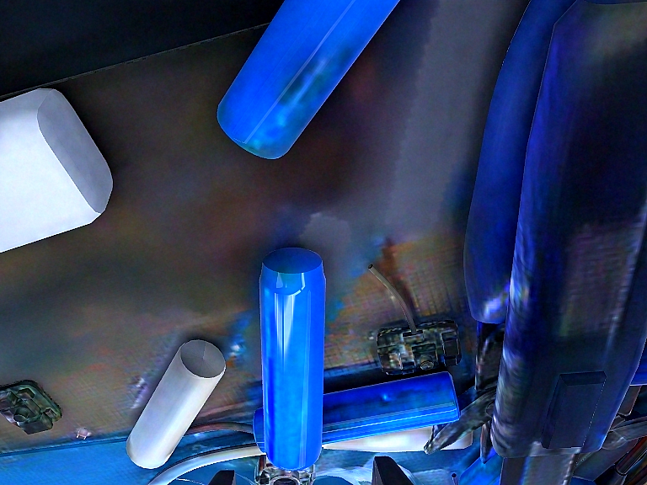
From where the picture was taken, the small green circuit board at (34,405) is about 0.161 metres away.
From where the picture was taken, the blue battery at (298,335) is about 0.128 metres away.
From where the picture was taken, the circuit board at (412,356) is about 0.155 metres away.
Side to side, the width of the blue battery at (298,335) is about 0.013 metres.
